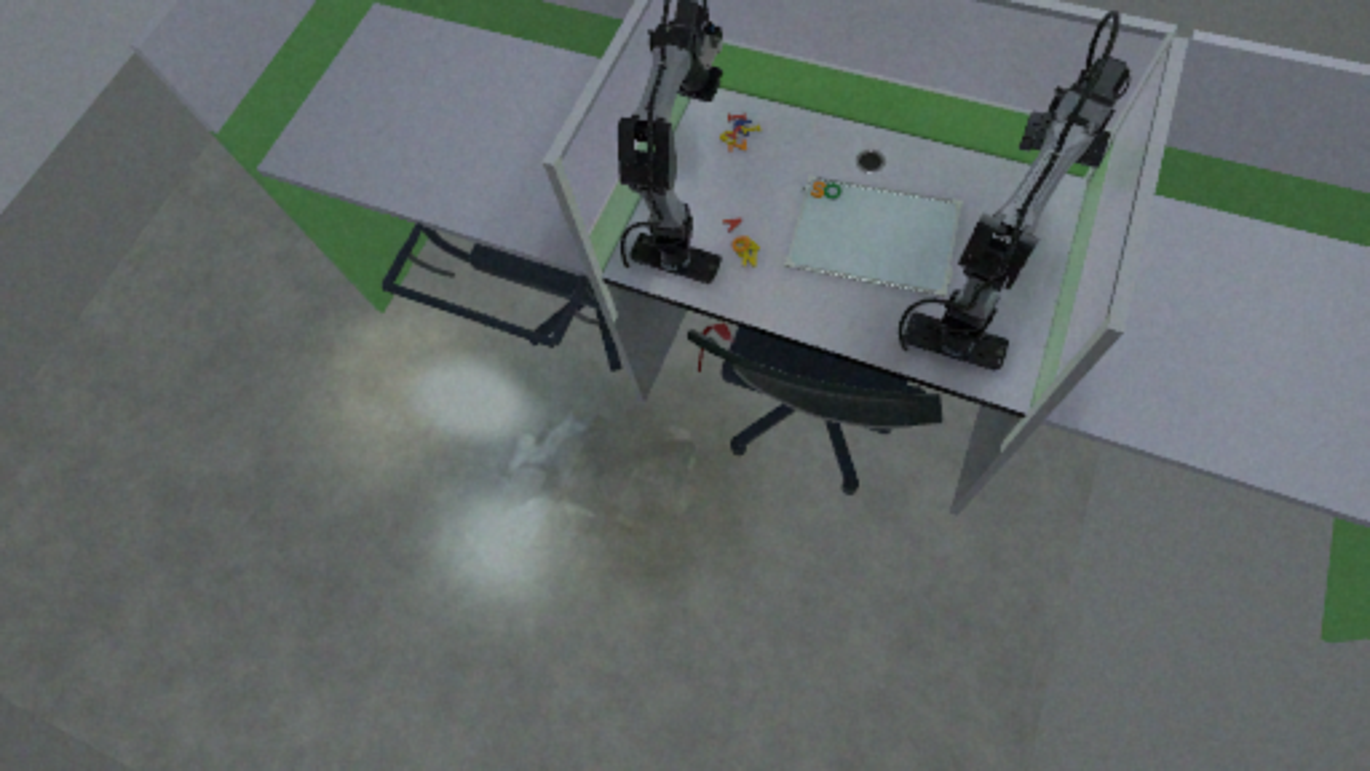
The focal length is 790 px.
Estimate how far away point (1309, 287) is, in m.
1.617
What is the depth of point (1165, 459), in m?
1.516
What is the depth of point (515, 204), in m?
1.877
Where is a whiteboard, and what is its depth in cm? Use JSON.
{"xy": [881, 244], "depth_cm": 174.0}
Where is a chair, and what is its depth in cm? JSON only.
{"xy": [862, 394], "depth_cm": 155.1}
